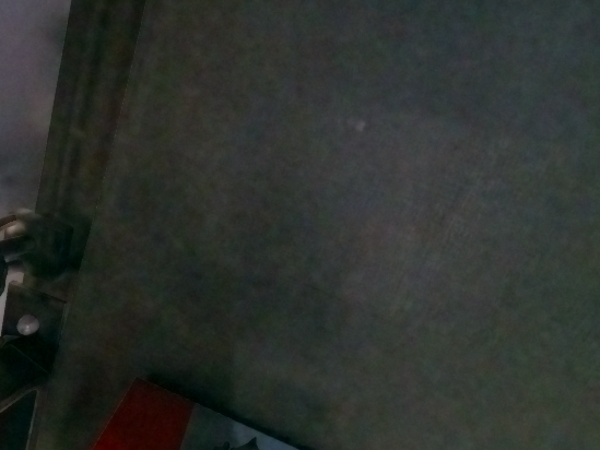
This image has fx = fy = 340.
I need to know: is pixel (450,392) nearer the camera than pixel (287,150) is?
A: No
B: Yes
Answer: A
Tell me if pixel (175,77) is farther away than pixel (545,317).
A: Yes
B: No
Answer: B
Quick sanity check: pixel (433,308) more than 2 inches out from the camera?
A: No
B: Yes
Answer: B
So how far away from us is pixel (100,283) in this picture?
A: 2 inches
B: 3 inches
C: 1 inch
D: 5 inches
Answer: D
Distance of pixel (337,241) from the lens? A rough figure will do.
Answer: 4 inches.
